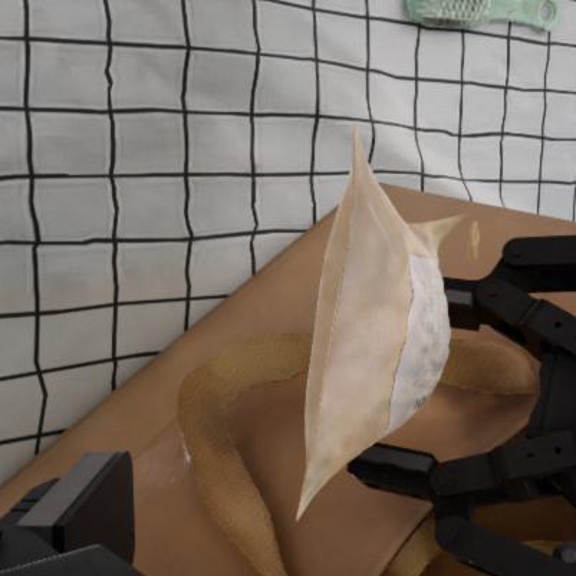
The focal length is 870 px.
<question>Sideways adjustment for the spot at [61, 444]? Tell me briefly.</question>
<answer>Best guess: 0.17 metres left.</answer>
<question>Which way should I jog the tool to line it up with the spot at [276, 428], left or right? Tell me briefly.</question>
<answer>From what I can see, left.</answer>
<question>How much reach is still needed along the approach axis to get level with the spot at [276, 428]? Answer in a sentence.</question>
<answer>I'd say 0.28 metres.</answer>
<question>How much more must the gripper move forward for its fingers to be level with the spot at [61, 444]? Tell me briefly.</question>
<answer>Looks like 0.34 metres.</answer>
